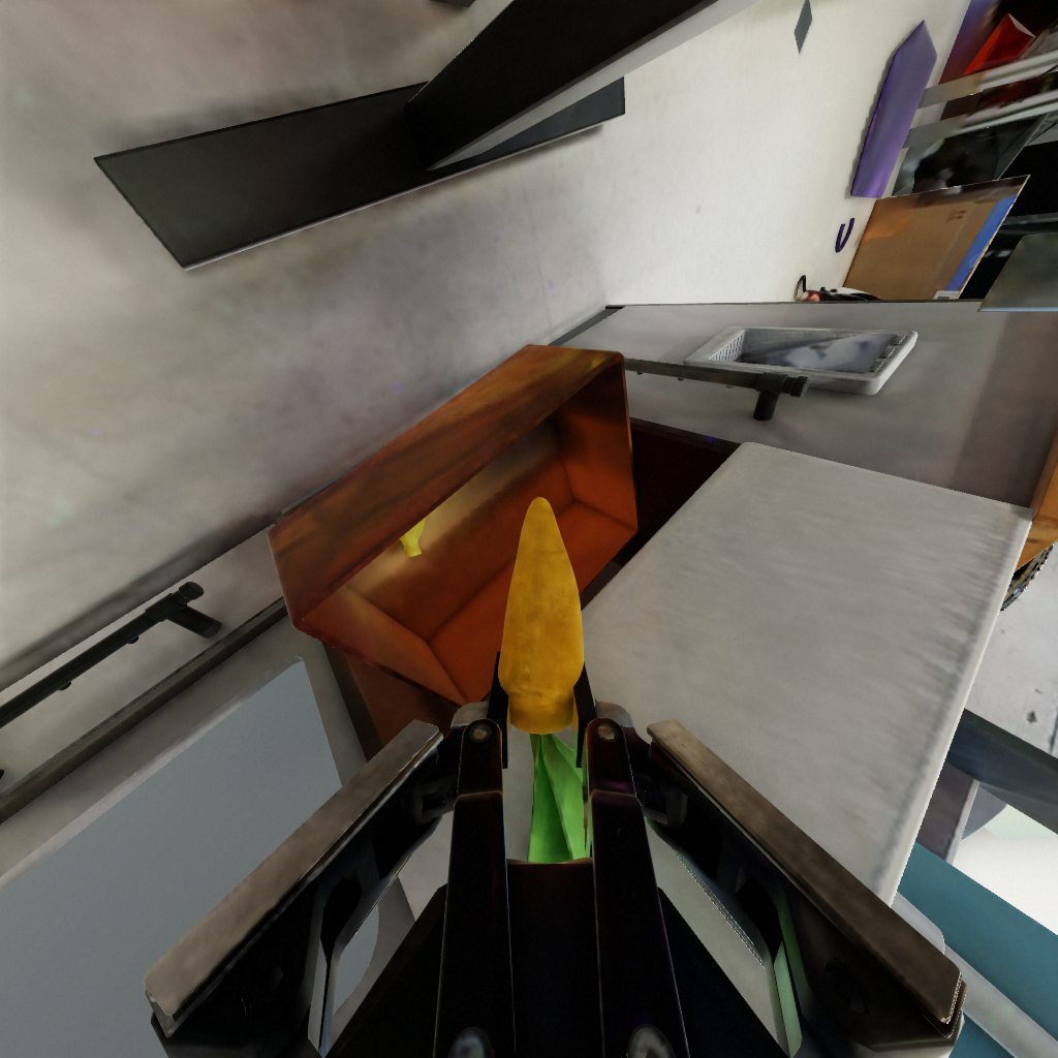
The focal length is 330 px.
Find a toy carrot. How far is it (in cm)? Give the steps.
Position in the image: (543, 687)
Edge pixels: (499, 680), (577, 680)
Apparent span = 577 - 499 = 78 px
True span ≈ 3.0 cm
Distance from the camera = focal length · true span / apparent span = 330 · 3.0 / 78 = 12.7 cm
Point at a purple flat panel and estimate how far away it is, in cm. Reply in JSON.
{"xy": [864, 182], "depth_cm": 113.6}
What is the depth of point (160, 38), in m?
0.250
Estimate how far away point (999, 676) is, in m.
0.317
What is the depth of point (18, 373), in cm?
27.0
